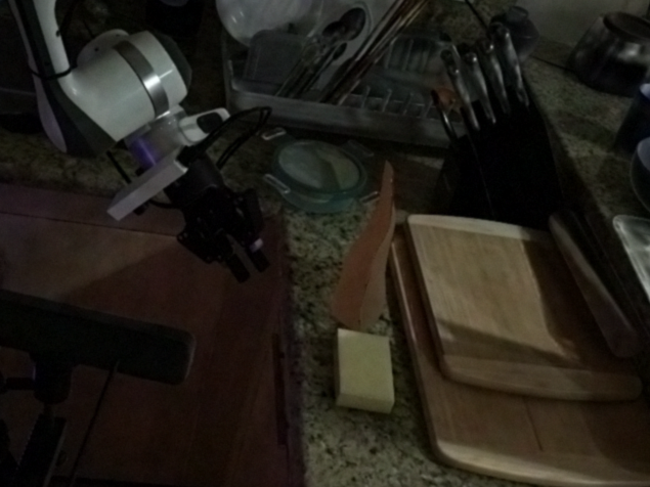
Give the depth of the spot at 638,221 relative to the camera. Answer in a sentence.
From the viewpoint of this photo, the spot at 638,221 is 134 cm away.

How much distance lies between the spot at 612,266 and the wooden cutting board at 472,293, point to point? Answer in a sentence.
The real-world distance between the spot at 612,266 and the wooden cutting board at 472,293 is approximately 22 cm.

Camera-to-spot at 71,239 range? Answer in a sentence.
The spot at 71,239 appears at a camera distance of 142 cm.

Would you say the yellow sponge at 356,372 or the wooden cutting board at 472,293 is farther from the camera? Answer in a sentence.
Of the yellow sponge at 356,372 and the wooden cutting board at 472,293, the more remote from the camera is the wooden cutting board.

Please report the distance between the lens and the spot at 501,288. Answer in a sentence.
In this image, the depth of the spot at 501,288 is roughly 128 cm.

